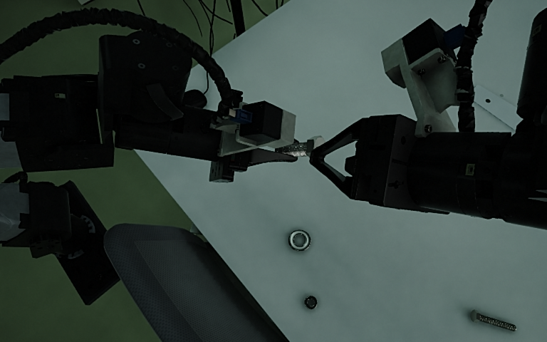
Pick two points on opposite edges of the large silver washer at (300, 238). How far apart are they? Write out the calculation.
True size ≈ 3.5 cm
Endpoints: (300, 230), (300, 251)
Size in pixels = 251 - 230 = 21 px
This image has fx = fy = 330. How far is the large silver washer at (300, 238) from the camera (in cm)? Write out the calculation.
Distance from the camera = focal length · true size / size in pixels = 330 · 3.5 / 21 = 55.0 cm
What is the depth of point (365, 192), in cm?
25.3
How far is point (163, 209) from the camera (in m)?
1.367
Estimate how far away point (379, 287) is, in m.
0.530
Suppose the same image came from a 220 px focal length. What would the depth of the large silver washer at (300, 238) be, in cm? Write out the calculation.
Distance from the camera = focal length · true size / size in pixels = 220 · 3.5 / 21 = 36.7 cm
